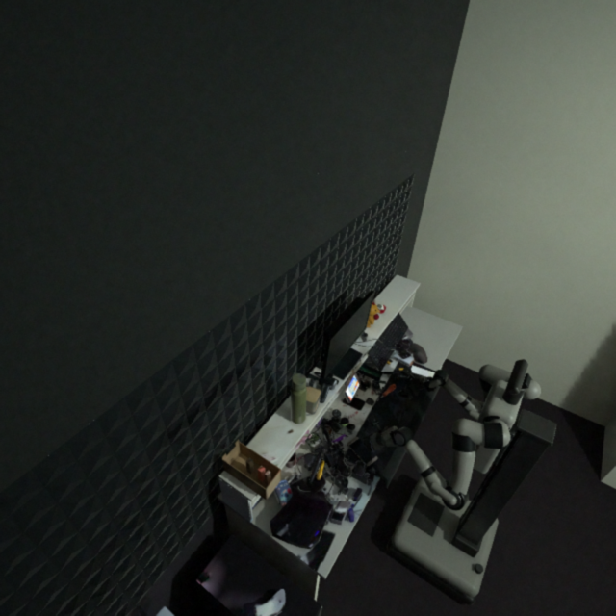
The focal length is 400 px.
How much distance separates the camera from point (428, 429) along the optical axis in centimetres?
296.5

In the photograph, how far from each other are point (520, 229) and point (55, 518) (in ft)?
9.205

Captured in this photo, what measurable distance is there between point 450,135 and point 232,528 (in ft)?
8.552

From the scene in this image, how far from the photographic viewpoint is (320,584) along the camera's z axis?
2.180 m

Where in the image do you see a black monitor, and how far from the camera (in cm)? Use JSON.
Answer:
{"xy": [342, 336], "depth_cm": 191.5}

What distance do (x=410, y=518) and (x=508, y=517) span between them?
0.701 metres

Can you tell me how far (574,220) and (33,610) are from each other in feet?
9.973

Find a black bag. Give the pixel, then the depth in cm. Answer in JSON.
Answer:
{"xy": [315, 513], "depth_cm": 169.4}

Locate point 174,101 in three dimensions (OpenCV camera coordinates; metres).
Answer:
(-0.293, -0.454, 0.889)

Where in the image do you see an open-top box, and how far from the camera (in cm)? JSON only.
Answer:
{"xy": [235, 455], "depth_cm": 169.1}

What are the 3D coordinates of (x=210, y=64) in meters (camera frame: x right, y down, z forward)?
(-0.225, -0.562, 0.931)

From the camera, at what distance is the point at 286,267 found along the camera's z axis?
157.6 centimetres

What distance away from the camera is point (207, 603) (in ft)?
5.809

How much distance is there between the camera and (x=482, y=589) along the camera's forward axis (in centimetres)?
218.7

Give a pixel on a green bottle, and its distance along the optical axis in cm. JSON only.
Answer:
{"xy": [299, 415], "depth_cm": 180.5}

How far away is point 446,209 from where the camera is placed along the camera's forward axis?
2.855 m

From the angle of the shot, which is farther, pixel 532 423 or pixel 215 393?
pixel 532 423

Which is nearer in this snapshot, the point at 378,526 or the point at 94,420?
the point at 94,420

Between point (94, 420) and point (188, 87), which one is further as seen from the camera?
point (94, 420)

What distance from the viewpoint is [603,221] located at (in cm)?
237.4

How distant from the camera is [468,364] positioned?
3440 mm
